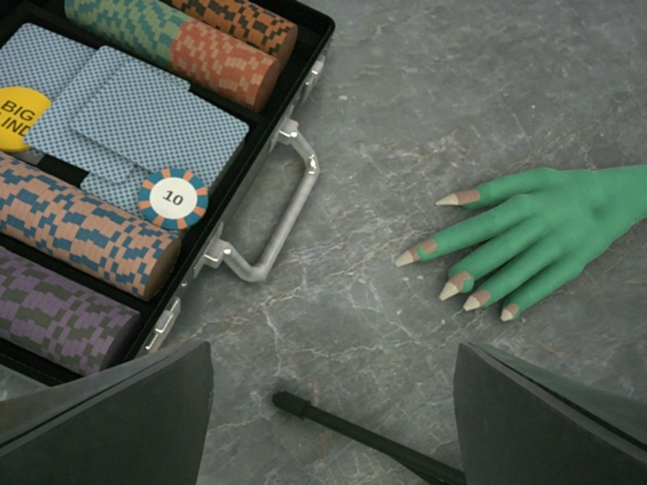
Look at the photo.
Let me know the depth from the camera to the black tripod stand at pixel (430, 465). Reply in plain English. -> As far as I can tell, the black tripod stand at pixel (430, 465) is 26.1 centimeters from the camera.
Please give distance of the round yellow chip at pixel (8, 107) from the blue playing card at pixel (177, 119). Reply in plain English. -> Measured in 3D, the distance from the round yellow chip at pixel (8, 107) to the blue playing card at pixel (177, 119) is 9.7 centimeters.
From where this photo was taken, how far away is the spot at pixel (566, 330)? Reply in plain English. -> The z-distance from the camera to the spot at pixel (566, 330) is 36.6 centimeters.
